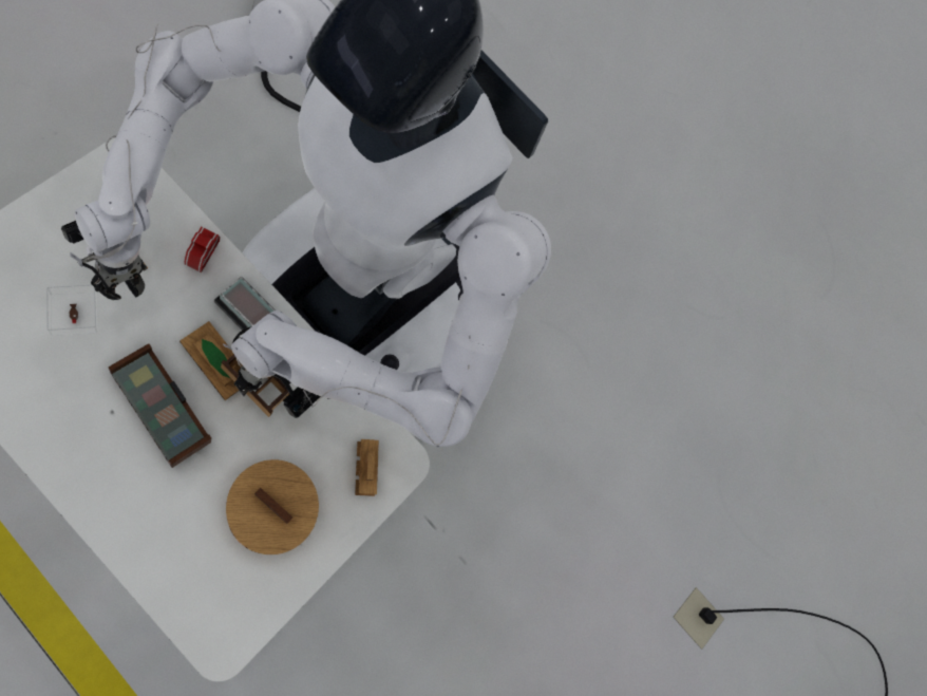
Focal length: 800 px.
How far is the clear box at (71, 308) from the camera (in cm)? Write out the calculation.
Physical size ≈ 9.8 cm
Edges: (71, 286), (72, 334)
Size in the image = √((72 − 71)² + (334 − 286)²) = 48 px
Depth = focal length × physical size / size in the image = 800 × 9.8 / 48 = 163.3 cm
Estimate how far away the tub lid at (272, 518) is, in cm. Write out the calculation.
Physical size ≈ 17.5 cm
Edges: (272, 459), (272, 554)
Size in the image = 554 − 459 = 95 px
Depth = focal length × physical size / size in the image = 800 × 17.5 / 95 = 147.4 cm
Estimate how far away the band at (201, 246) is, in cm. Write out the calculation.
Physical size ≈ 8.7 cm
Edges: (191, 268), (210, 231)
Size in the image = √((210 − 191)² + (268 − 231)²) = 42 px
Depth = focal length × physical size / size in the image = 800 × 8.7 / 42 = 165.7 cm
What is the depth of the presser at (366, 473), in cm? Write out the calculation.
Physical size ≈ 11.0 cm
Edges: (365, 495), (368, 439)
Size in the image = √((368 − 365)² + (495 − 439)²) = 56 px
Depth = focal length × physical size / size in the image = 800 × 11.0 / 56 = 157.1 cm
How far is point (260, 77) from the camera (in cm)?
269.1
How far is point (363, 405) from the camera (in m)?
1.314
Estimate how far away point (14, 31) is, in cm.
252.7
